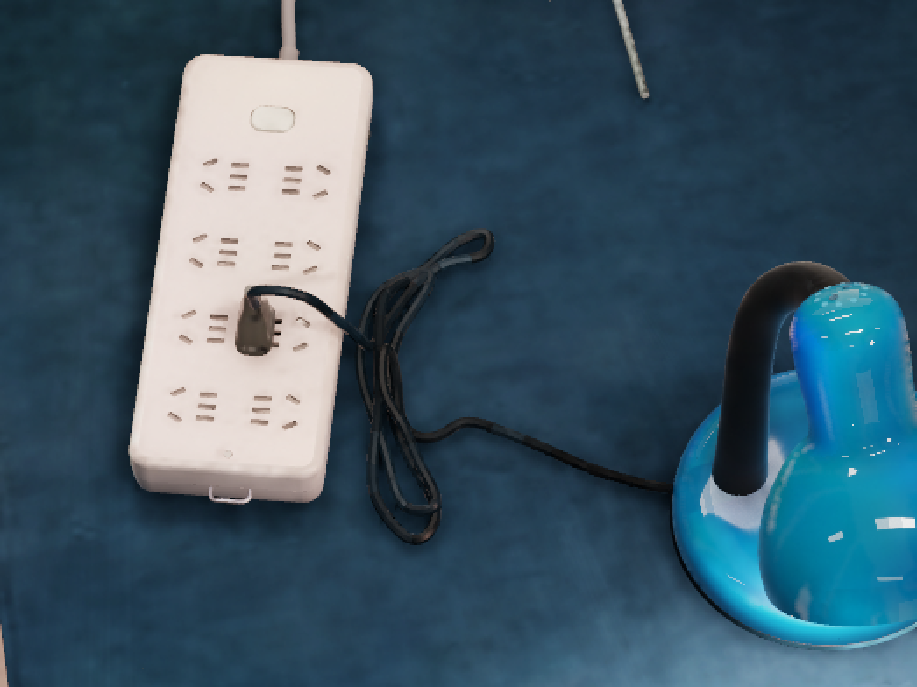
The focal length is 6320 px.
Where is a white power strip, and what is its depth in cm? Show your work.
Location: (304, 144)
Edges: (156, 261), (348, 287)
Apparent span = sqrt((348 - 156)^2 + (287 - 261)^2) = 194 px
True span ≈ 9.0 cm
Depth = focal length * true span / apparent span = 6320 * 9.0 / 194 = 293.2 cm
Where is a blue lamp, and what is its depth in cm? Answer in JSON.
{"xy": [812, 517], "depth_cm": 261.9}
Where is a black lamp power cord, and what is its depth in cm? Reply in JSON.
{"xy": [383, 393], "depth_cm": 290.3}
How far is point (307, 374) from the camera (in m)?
2.892
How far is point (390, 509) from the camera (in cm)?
288.8
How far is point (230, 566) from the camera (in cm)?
288.1
